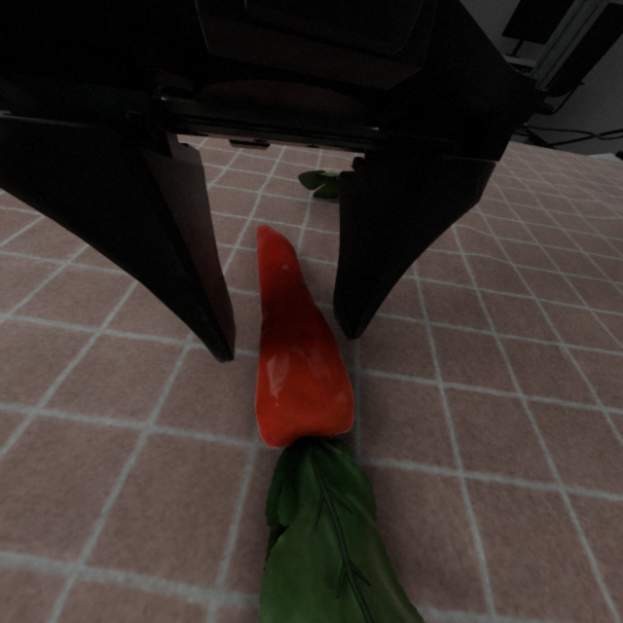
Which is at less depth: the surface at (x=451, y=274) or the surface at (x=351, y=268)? The surface at (x=351, y=268).
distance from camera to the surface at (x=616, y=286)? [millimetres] 172 millimeters.
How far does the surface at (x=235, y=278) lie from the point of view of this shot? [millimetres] 129 millimeters.
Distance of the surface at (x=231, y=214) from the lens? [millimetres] 167 millimeters.
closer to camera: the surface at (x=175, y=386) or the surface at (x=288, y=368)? The surface at (x=288, y=368).
